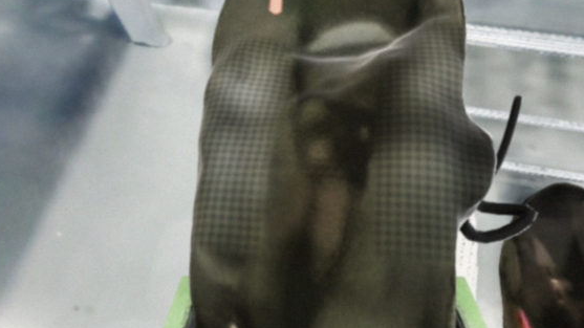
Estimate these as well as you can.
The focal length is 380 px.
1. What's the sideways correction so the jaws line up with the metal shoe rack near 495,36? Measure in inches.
right by 5.1 in
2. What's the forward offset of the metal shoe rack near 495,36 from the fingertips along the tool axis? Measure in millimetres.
around 176 mm
